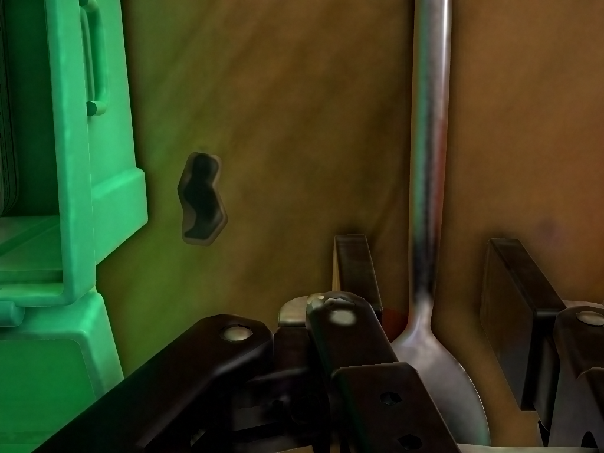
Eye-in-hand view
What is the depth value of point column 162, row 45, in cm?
16.7 centimetres.

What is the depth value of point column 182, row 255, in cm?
17.5 centimetres.

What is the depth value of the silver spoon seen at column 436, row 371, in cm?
17.5 centimetres.

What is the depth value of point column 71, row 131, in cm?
11.0 centimetres.

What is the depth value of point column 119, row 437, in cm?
9.3 centimetres.

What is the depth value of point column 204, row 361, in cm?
10.9 centimetres.

